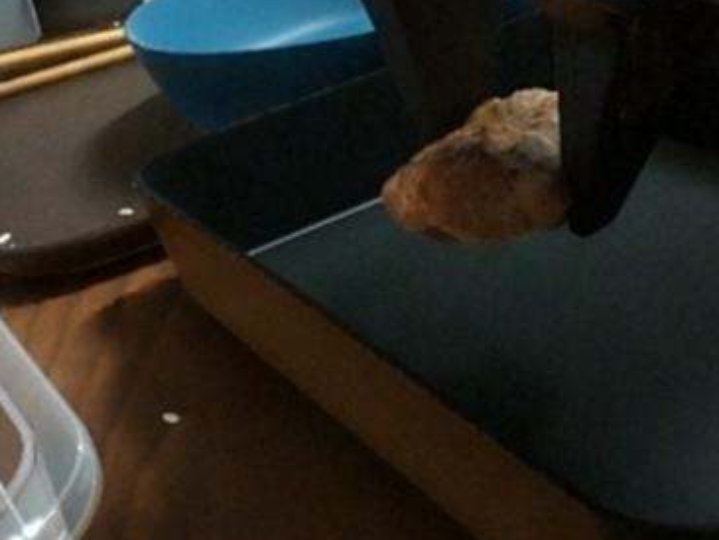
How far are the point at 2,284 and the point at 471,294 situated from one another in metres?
0.186

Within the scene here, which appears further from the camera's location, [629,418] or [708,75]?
[708,75]

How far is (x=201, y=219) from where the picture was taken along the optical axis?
424 millimetres

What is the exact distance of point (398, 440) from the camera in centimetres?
28.4

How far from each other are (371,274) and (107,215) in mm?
140

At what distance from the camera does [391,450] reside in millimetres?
295

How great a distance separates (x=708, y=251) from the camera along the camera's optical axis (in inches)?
14.22

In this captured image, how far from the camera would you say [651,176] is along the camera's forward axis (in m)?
0.416

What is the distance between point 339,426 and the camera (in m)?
0.331

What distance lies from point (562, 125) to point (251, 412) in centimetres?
13.5

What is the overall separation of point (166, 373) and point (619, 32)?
200 millimetres

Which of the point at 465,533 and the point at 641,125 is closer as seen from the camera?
the point at 641,125

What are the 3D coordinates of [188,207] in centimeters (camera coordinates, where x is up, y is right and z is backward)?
(2.0, -5.5, -42.1)

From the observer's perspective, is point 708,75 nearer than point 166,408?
No

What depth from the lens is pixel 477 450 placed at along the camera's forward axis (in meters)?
0.238

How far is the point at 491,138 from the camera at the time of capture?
0.866ft

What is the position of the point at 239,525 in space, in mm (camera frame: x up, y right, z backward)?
(-59, -28, -302)
